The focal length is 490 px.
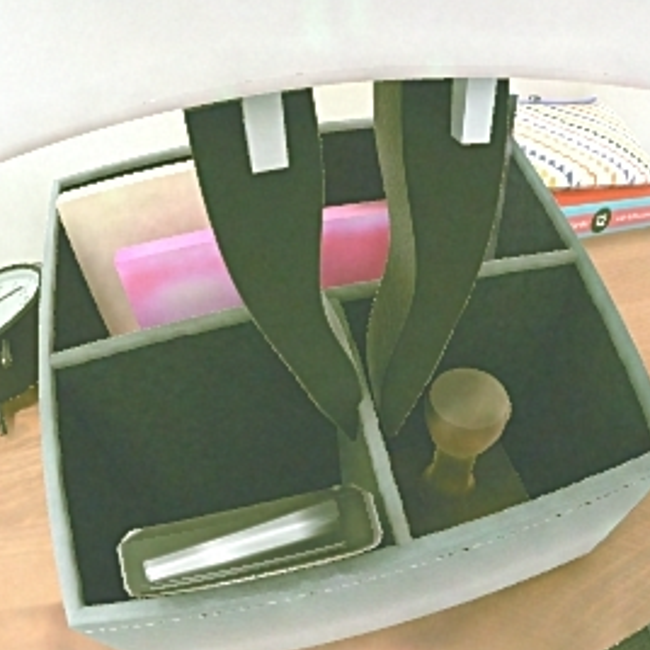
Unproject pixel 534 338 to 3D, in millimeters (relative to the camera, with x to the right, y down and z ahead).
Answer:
(77, 4, 170)

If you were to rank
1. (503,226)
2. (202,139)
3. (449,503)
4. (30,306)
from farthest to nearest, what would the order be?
1. (30,306)
2. (503,226)
3. (449,503)
4. (202,139)

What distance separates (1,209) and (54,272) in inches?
11.20

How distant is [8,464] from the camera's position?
224 mm

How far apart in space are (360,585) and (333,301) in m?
0.076

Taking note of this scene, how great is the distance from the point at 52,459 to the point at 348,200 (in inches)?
5.61

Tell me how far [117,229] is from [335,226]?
0.076 metres

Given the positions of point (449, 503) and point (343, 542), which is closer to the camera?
point (343, 542)

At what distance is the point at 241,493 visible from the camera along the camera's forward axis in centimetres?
18.9

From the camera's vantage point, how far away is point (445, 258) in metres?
0.095

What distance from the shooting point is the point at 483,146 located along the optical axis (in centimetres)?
8.1

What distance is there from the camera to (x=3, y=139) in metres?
0.050

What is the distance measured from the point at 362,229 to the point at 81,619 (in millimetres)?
138

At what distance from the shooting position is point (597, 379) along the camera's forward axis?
14.7cm

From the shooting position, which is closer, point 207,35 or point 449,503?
point 207,35

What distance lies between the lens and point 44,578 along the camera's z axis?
0.177 m

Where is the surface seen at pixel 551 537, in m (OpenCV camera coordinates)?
(0.069, 0.064, 0.128)

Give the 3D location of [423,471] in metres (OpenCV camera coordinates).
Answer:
(0.039, 0.057, 0.184)

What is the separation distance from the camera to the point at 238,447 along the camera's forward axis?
169mm

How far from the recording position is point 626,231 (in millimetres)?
353

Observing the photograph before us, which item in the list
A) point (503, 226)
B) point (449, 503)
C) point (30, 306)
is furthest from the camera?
point (30, 306)

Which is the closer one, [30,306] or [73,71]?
[73,71]

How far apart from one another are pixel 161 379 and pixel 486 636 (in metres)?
0.150
